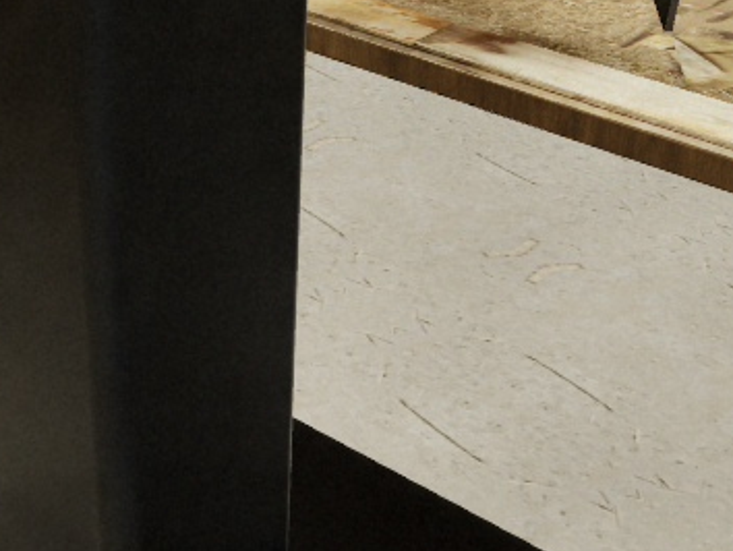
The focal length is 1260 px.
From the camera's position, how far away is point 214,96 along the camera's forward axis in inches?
27.36

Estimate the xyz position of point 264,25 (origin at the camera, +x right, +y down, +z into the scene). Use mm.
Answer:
(-58, -142, 708)

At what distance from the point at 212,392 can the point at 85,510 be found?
10.5 centimetres

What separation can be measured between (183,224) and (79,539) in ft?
0.738

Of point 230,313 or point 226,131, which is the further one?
point 230,313

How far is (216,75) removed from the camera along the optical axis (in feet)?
2.264

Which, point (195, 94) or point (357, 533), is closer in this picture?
point (195, 94)

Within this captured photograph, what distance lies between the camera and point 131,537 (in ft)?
2.572

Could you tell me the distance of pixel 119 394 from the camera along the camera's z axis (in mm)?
724

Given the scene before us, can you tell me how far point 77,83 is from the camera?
623 mm

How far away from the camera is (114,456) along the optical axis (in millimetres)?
746

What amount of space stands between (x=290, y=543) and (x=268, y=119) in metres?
0.539

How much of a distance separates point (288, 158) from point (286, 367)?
0.161 meters

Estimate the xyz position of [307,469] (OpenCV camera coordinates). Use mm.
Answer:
(-59, 191, 1253)

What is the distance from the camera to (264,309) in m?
0.813

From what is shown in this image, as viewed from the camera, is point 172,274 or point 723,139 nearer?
point 172,274

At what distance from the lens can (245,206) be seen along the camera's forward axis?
2.480 feet
